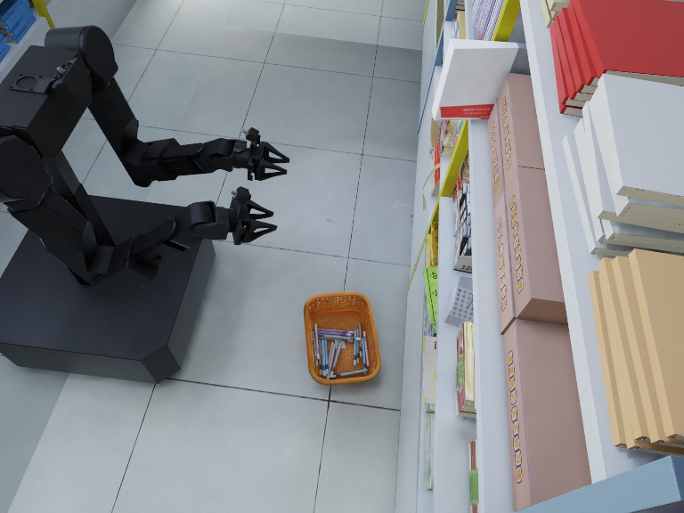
So which is further, the pale pink carton at column 495, row 136 or the orange plastic basket at column 313, row 371?
The orange plastic basket
What's the range from the camera to the point at column 419, row 378, in feet?
4.7 ft
Is the point at column 10, row 280 nearer the camera than the point at column 453, row 343 is? Reply YES or NO.
NO
